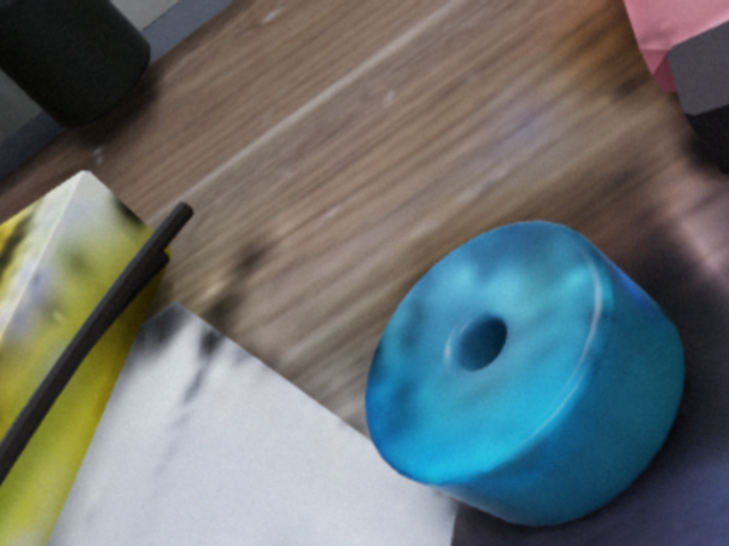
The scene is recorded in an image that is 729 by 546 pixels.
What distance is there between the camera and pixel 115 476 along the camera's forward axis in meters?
0.352

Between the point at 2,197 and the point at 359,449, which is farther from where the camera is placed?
the point at 2,197

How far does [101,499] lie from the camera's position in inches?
13.77

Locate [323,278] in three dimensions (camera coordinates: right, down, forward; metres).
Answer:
(-0.011, 0.002, 0.354)

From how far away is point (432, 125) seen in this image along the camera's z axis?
1.213 ft

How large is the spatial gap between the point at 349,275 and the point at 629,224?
8.3cm

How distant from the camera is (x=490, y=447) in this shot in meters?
0.231

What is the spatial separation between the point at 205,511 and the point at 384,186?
10.3 centimetres

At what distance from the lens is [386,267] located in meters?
0.341

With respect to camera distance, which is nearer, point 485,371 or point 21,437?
point 485,371

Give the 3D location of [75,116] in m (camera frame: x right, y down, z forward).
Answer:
(-0.106, -0.057, 0.484)

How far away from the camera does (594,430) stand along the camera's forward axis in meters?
0.234

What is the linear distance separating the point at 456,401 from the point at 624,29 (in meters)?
0.142

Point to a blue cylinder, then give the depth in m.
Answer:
(502, 430), 0.231 m

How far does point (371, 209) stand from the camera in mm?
362

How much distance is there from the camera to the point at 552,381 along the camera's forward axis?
0.232m

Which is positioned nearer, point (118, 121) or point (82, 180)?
point (82, 180)

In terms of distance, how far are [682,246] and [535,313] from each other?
2.06 inches
